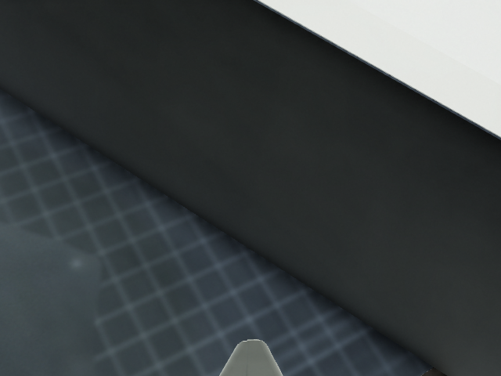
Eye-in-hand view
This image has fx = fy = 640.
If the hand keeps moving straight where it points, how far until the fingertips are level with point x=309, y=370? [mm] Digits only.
56

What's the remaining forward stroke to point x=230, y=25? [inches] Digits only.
2.0

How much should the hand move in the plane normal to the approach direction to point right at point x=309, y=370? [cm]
right by 1.5; down by 5.2

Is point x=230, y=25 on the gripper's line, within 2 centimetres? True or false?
False.

